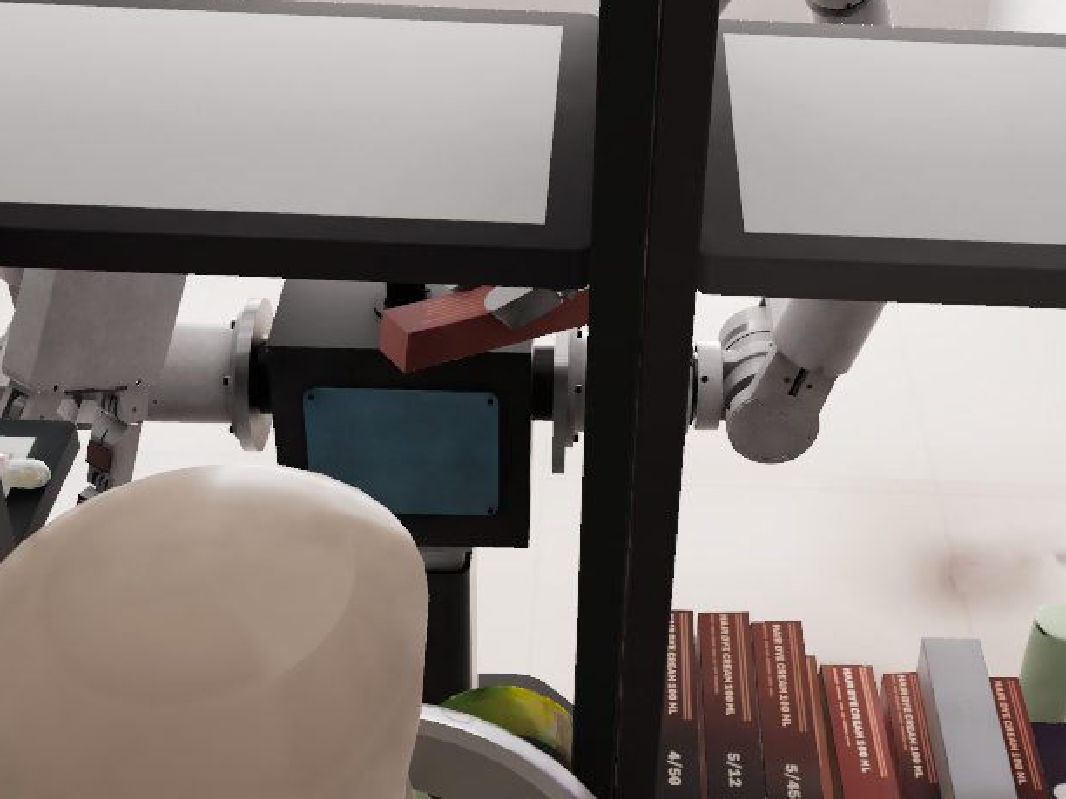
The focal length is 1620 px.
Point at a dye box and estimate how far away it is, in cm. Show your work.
Pixel: (969, 770)
Edge pixels: (928, 726), (997, 712)
Size in pixels = sqrt((997 - 928)^2 + (726 - 712)^2) = 70 px
Real size: about 5.3 cm
Depth = focal length * real size / size in pixels = 1620 * 5.3 / 70 = 122.7 cm
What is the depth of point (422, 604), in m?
0.719
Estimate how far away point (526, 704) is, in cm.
134.8
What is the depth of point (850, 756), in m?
1.210
